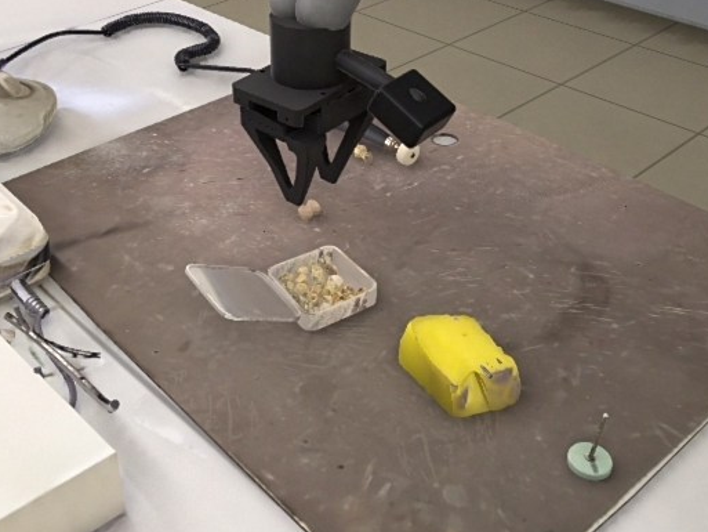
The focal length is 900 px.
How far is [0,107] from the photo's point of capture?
762mm

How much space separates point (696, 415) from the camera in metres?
0.557

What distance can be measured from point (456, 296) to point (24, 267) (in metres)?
0.300

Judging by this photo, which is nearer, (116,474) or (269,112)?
(116,474)

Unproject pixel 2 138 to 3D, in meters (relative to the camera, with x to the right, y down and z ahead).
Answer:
(-0.309, -0.110, 0.756)

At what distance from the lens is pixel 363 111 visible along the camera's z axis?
2.142 feet

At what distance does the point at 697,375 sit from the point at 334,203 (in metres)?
0.285

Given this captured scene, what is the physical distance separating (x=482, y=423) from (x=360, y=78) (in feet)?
0.762

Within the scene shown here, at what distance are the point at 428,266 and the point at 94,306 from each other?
23.8 cm

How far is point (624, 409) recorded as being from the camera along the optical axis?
55.8cm

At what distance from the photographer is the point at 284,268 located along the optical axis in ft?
2.089

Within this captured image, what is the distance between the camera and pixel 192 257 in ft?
2.158

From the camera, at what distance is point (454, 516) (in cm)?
49.2

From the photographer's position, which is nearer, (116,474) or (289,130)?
(116,474)

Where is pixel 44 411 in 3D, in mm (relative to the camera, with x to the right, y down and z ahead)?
(-165, 77, 475)

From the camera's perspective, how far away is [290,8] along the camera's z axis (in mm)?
593

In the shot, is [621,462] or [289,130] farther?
[289,130]
